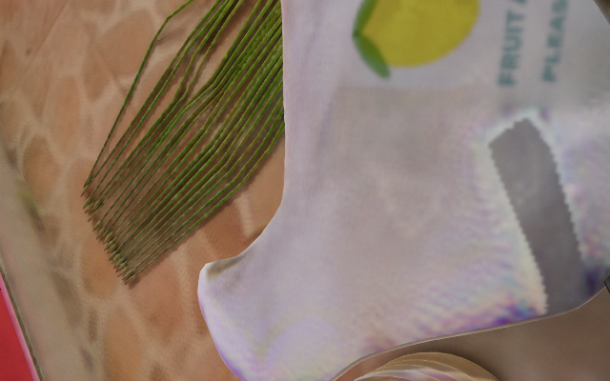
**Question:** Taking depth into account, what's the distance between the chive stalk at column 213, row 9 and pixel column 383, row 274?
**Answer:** About 16 inches.

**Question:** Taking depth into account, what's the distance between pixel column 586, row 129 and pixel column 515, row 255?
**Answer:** About 3 inches.

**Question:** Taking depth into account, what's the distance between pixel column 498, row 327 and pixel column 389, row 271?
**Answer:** About 3 inches.

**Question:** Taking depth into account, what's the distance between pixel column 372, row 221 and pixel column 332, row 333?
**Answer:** About 3 inches.

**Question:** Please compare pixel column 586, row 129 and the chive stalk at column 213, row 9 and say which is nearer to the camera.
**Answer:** Pixel column 586, row 129.

